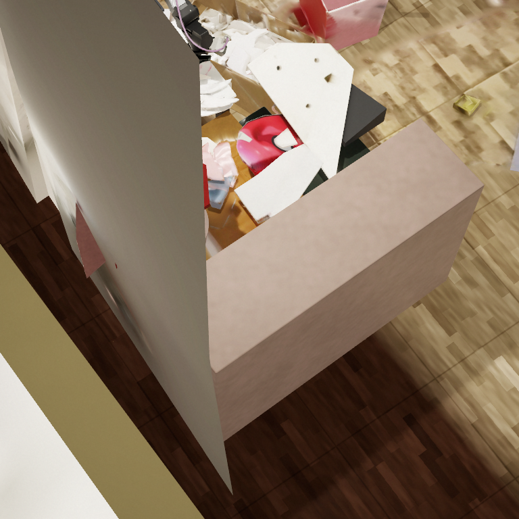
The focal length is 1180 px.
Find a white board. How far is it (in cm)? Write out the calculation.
Position in the image: (293, 84)
Edges: (287, 121), (353, 74)
Span in the image = sqrt((353 - 287)^2 + (121 - 74)^2) = 81 px
Physical span: about 30.1 cm
Distance = focal length * physical span / span in the image = 1180 * 30.1 / 81 = 438.5 cm
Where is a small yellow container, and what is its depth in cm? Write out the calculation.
Position in the image: (467, 101)
Edges: (457, 100), (475, 108)
Span in the image = sqrt((475 - 457)^2 + (108 - 100)^2) = 20 px
Physical span: about 8.6 cm
Distance = focal length * physical span / span in the image = 1180 * 8.6 / 20 = 507.4 cm
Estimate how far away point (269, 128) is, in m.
4.427
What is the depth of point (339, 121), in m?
4.368
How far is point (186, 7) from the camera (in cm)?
427.3
